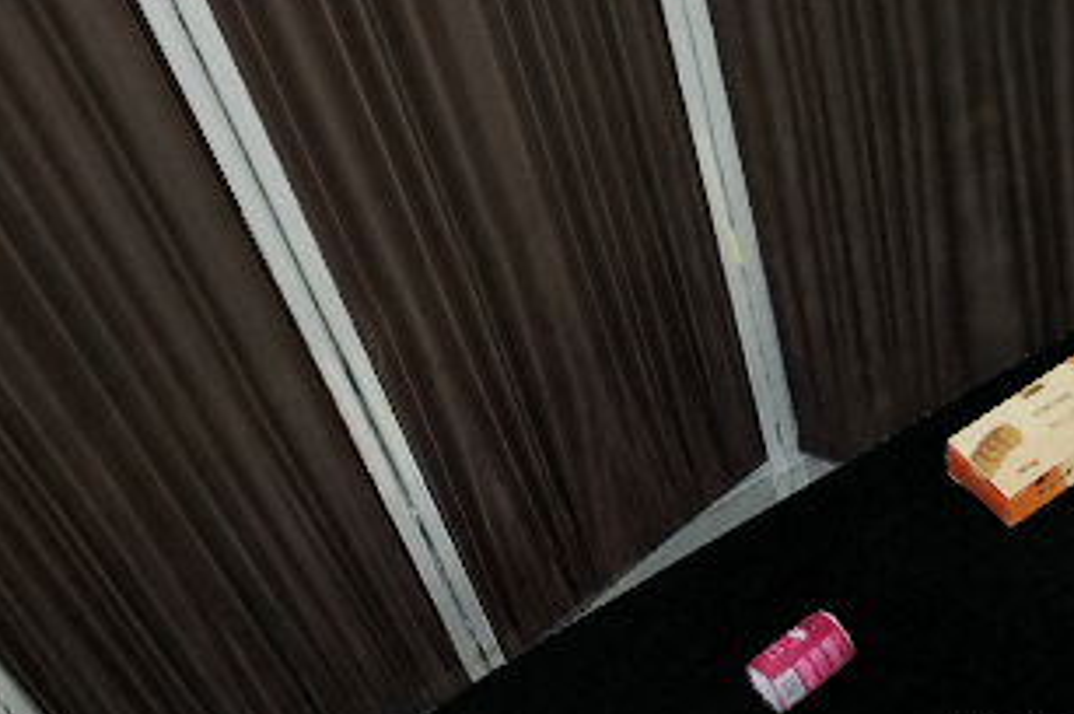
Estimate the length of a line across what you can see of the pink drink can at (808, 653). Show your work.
Physical span ≈ 9.8 cm
Endpoints: (759, 694), (842, 627)
Span in the image = √((842 − 759)² + (694 − 627)²) = 107 px
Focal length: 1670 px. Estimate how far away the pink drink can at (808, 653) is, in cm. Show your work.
Distance = focal length × physical span / span in the image = 1670 × 9.8 / 107 = 153.0 cm
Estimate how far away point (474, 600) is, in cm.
206.5
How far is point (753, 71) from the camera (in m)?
1.849
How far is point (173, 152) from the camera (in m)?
1.538
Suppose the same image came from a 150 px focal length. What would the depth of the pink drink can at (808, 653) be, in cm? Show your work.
Distance = focal length × physical span / span in the image = 150 × 9.8 / 107 = 13.7 cm
